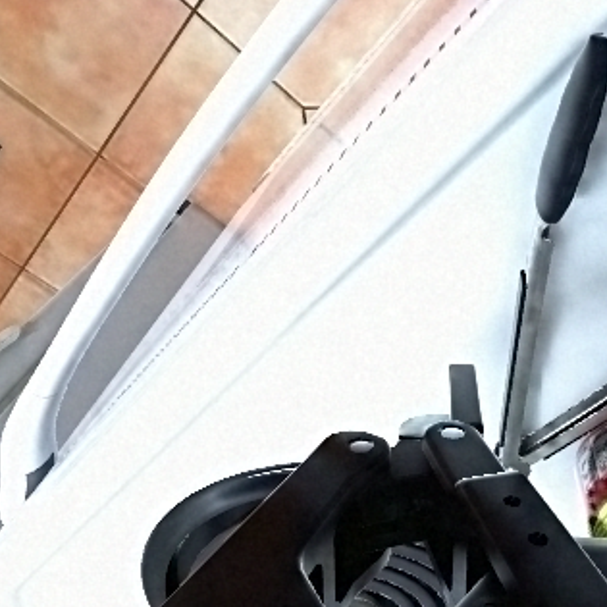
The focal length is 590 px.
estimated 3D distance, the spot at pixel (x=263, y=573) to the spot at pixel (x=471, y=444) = 47 mm.
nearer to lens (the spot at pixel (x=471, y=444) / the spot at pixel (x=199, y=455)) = The spot at pixel (x=471, y=444).
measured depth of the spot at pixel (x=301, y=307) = 233 mm.
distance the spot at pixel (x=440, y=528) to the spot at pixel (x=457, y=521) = 20 mm.
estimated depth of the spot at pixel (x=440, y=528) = 116 mm.
